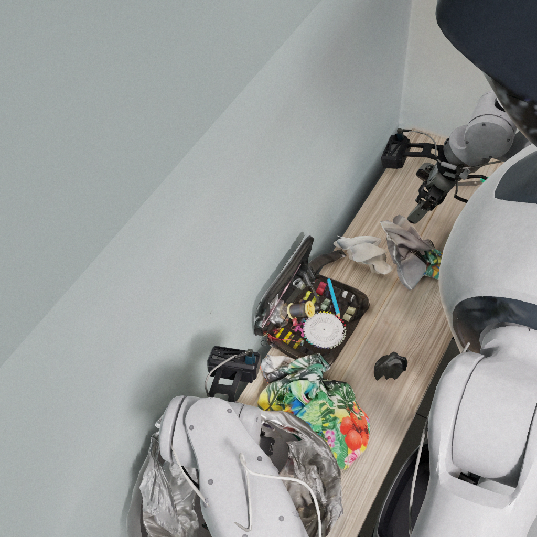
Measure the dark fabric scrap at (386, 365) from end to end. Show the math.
Real size ≈ 6.2 cm
Edge pixels: (374, 366), (407, 364)
Apparent size = sqrt((407 - 374)^2 + (366 - 364)^2) = 33 px
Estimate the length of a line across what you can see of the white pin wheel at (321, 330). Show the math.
Real size ≈ 8.0 cm
Edge pixels: (302, 330), (343, 330)
Apparent size = 343 - 302 = 41 px
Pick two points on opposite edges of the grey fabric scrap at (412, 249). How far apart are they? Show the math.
Real size ≈ 14.1 cm
Edge pixels: (399, 214), (422, 276)
Apparent size = sqrt((422 - 399)^2 + (276 - 214)^2) = 66 px
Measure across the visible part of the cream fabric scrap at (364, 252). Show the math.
Real size ≈ 6.9 cm
Edge pixels: (358, 263), (374, 236)
Apparent size = sqrt((374 - 358)^2 + (263 - 236)^2) = 31 px
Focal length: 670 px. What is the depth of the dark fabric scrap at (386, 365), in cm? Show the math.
Depth = focal length * real size / apparent size = 670 * 6.2 / 33 = 125.9 cm
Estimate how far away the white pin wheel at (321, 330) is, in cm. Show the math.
Depth = focal length * real size / apparent size = 670 * 8.0 / 41 = 130.7 cm
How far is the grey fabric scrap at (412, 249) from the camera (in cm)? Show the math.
Depth = focal length * real size / apparent size = 670 * 14.1 / 66 = 143.1 cm
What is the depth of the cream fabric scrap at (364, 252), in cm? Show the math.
Depth = focal length * real size / apparent size = 670 * 6.9 / 31 = 149.1 cm
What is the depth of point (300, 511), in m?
1.047
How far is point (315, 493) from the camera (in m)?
1.048
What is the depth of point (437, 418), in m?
0.621
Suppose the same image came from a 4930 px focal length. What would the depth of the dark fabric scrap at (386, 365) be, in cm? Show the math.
Depth = focal length * real size / apparent size = 4930 * 6.2 / 33 = 926.2 cm
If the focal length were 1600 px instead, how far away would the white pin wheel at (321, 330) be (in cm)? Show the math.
Depth = focal length * real size / apparent size = 1600 * 8.0 / 41 = 312.2 cm
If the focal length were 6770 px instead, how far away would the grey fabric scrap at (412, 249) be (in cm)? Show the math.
Depth = focal length * real size / apparent size = 6770 * 14.1 / 66 = 1446.3 cm
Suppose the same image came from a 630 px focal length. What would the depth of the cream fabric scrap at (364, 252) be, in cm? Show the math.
Depth = focal length * real size / apparent size = 630 * 6.9 / 31 = 140.2 cm
